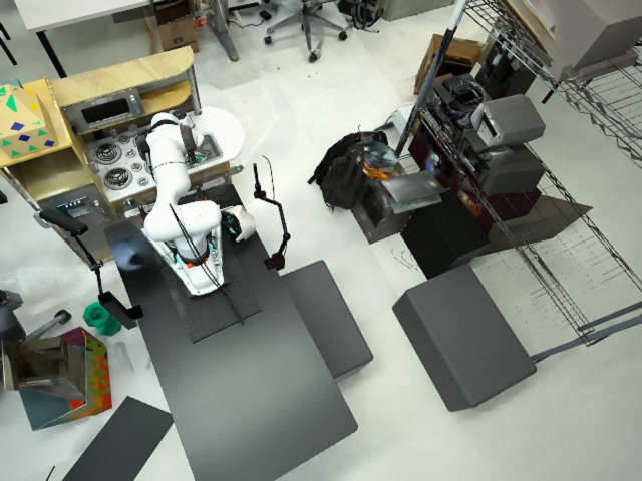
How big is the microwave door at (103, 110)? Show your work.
True span ~ 31.0 cm
Edge pixels: (70, 120), (141, 100)
Apparent span = sqrt((141 - 70)**2 + (120 - 100)**2) = 74 px
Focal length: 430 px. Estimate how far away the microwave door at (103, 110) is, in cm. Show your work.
Distance = focal length * true span / apparent span = 430 * 31.0 / 74 = 180.1 cm
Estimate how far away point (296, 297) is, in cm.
216.8
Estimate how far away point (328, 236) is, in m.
2.78
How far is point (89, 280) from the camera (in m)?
2.48
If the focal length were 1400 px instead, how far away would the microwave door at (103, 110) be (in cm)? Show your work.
Distance = focal length * true span / apparent span = 1400 * 31.0 / 74 = 586.5 cm
